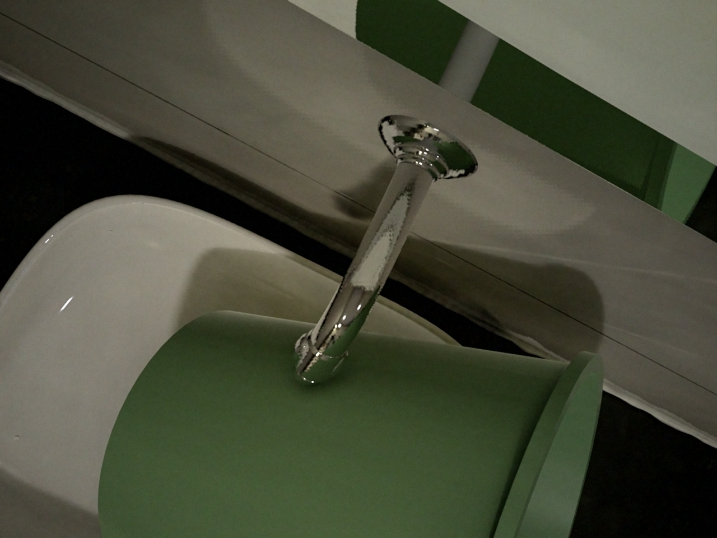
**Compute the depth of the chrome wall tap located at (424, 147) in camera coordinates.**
0.519 m

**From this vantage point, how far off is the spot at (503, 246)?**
0.651 m

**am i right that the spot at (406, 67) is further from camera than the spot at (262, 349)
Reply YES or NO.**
NO

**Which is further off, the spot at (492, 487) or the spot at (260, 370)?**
the spot at (260, 370)

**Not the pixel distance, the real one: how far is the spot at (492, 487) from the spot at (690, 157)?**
0.208 m

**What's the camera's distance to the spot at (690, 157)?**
0.401 m

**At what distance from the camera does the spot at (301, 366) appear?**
0.535 m

